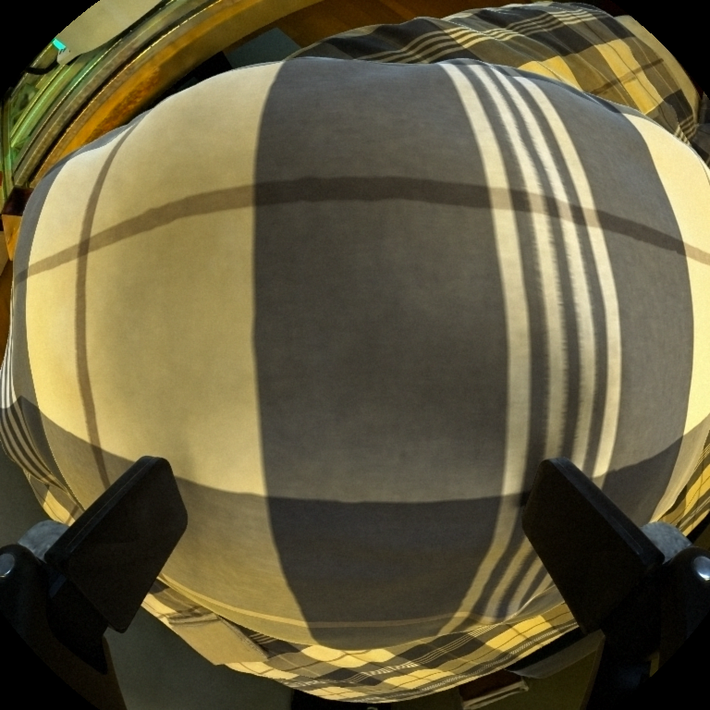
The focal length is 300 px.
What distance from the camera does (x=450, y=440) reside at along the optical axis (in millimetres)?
66

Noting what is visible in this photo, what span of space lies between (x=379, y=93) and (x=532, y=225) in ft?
0.190

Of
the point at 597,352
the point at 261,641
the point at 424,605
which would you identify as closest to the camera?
the point at 597,352

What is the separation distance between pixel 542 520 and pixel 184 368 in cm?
9.6

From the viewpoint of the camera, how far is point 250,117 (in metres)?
0.064

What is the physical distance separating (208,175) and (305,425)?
71mm

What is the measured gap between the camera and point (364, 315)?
0.067 metres

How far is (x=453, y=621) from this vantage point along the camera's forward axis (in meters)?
0.090

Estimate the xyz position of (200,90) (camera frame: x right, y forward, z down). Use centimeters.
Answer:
(-5.7, 6.9, -9.7)

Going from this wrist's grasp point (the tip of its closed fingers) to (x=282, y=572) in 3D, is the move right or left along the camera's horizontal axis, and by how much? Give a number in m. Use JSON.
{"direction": "left", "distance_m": 0.021}

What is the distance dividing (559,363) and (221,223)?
9.2cm

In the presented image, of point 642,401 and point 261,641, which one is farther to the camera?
point 261,641

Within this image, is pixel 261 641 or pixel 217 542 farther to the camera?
pixel 261 641

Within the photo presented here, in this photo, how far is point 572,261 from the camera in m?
0.063

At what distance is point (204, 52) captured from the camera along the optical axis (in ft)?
0.538

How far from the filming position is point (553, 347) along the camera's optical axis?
63 mm

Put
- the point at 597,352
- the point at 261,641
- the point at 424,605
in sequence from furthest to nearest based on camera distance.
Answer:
the point at 261,641 → the point at 424,605 → the point at 597,352

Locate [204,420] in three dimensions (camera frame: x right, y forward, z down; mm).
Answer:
(-39, 70, 17)

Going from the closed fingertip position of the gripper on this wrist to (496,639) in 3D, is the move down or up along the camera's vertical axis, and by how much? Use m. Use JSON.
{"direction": "down", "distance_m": 0.671}

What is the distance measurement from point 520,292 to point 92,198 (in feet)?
0.501

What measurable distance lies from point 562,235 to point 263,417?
90 mm

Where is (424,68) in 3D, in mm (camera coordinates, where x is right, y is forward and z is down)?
(25, 72, -104)

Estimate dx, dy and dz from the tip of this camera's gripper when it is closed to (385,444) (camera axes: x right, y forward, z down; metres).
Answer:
(0.007, -0.004, -0.009)

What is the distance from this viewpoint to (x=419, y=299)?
0.216 ft

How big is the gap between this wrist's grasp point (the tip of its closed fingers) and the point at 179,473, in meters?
0.050

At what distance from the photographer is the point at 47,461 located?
11.7cm
